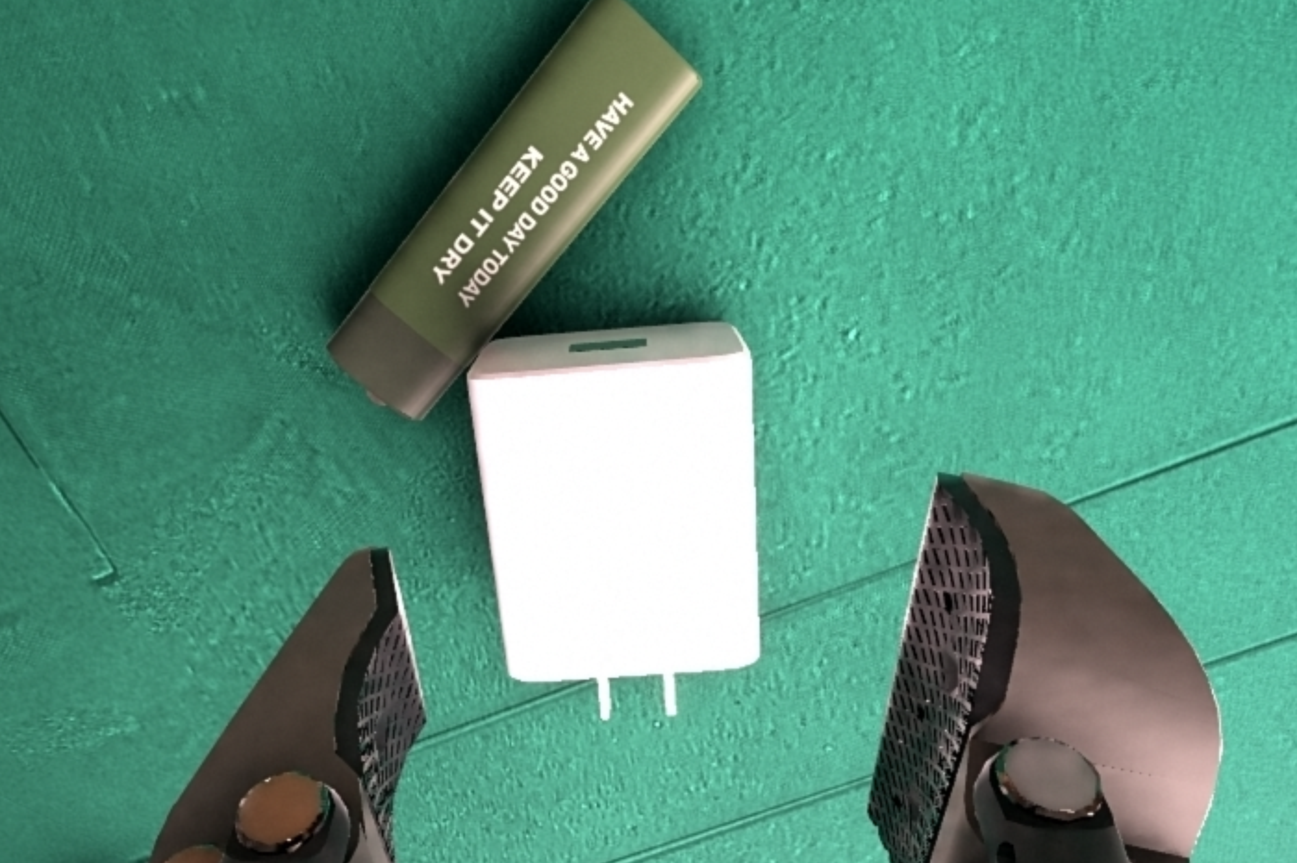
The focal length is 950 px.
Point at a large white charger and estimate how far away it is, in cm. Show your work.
Pixel: (619, 587)
Edges: (605, 329), (633, 675)
Apparent size = √((633 - 605)² + (675 - 329)²) = 347 px
Real size ≈ 6.4 cm
Distance = focal length × real size / apparent size = 950 × 6.4 / 347 = 17.5 cm
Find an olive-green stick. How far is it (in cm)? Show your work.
Pixel: (441, 276)
Edges: (360, 384), (655, 30)
Apparent size = √((655 - 360)² + (384 - 30)²) = 461 px
Real size ≈ 8.0 cm
Distance = focal length × real size / apparent size = 950 × 8.0 / 461 = 16.5 cm
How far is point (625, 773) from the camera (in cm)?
22.2
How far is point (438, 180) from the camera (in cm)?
17.4
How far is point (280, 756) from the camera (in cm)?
9.8
